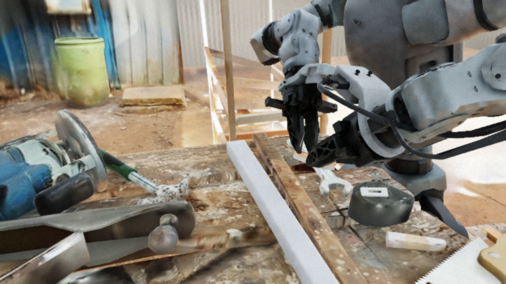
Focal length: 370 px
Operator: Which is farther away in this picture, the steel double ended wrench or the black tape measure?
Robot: steel double ended wrench
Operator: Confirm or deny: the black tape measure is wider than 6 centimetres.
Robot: Yes
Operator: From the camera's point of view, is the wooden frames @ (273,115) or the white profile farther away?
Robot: wooden frames
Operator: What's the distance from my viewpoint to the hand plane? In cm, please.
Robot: 49.3
